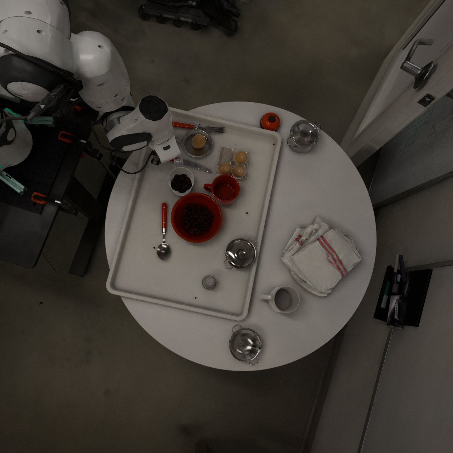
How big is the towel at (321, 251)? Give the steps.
Actual size ≈ 16.3 cm
Edges: (308, 238), (345, 274)
Apparent size = √((345 − 308)² + (274 − 238)²) = 52 px
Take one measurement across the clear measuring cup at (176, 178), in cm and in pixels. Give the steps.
Actual size ≈ 8.3 cm
Edges: (168, 185), (189, 170)
Apparent size = √((189 − 168)² + (185 − 170)²) = 26 px
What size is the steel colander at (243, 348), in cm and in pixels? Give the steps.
Actual size ≈ 10.1 cm
Edges: (241, 361), (248, 328)
Apparent size = √((248 − 241)² + (361 − 328)²) = 34 px
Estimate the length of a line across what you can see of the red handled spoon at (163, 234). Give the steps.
Actual size ≈ 18.7 cm
Edges: (163, 202), (163, 259)
Apparent size = 259 − 202 = 57 px
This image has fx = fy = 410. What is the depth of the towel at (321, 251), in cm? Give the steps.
Distance from the camera = focal length × actual size / apparent size = 410 × 16.3 / 52 = 128.5 cm
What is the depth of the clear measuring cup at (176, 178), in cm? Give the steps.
Distance from the camera = focal length × actual size / apparent size = 410 × 8.3 / 26 = 130.9 cm
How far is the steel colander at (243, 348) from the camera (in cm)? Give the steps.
Distance from the camera = focal length × actual size / apparent size = 410 × 10.1 / 34 = 121.8 cm
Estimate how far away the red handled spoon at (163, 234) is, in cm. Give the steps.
Distance from the camera = focal length × actual size / apparent size = 410 × 18.7 / 57 = 134.5 cm
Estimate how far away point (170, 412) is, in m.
1.91
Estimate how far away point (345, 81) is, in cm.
230.6
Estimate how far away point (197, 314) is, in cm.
129.8
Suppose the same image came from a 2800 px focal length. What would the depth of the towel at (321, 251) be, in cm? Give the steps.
Distance from the camera = focal length × actual size / apparent size = 2800 × 16.3 / 52 = 877.7 cm
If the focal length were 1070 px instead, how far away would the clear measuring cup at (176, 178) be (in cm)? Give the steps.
Distance from the camera = focal length × actual size / apparent size = 1070 × 8.3 / 26 = 341.6 cm
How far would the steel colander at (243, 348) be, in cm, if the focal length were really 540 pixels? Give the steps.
Distance from the camera = focal length × actual size / apparent size = 540 × 10.1 / 34 = 160.4 cm
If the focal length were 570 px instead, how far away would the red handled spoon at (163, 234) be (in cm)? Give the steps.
Distance from the camera = focal length × actual size / apparent size = 570 × 18.7 / 57 = 187.0 cm
